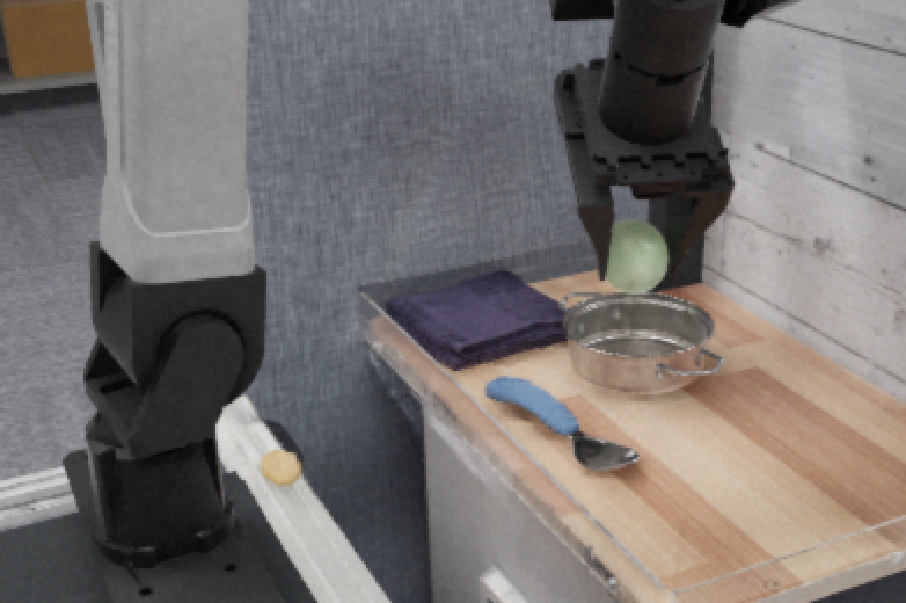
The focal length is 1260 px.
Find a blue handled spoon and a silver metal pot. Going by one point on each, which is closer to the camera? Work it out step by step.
Blue handled spoon: pixel (554, 418), depth: about 73.7 cm
Silver metal pot: pixel (652, 342), depth: about 85.6 cm
Depths: 73.7 < 85.6
Closer to the camera: blue handled spoon
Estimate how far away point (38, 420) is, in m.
2.038
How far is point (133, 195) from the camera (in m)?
0.541
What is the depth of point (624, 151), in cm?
72.8
